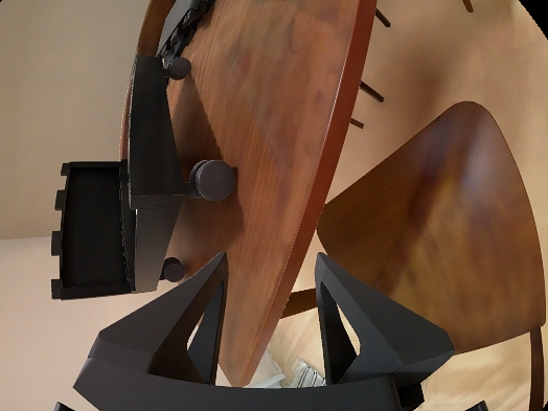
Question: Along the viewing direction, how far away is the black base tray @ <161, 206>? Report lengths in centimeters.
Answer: 21.7

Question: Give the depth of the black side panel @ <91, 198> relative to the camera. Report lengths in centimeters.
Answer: 45.3

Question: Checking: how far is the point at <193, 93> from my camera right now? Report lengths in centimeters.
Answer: 39.3

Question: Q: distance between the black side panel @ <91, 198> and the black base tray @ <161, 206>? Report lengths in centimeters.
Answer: 41.0

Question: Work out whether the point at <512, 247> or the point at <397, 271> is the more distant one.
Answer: point at <397, 271>

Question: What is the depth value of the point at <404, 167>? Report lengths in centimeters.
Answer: 38.2

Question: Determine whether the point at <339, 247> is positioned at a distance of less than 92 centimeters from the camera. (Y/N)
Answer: Y

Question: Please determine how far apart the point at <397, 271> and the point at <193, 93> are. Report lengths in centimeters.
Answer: 51.2

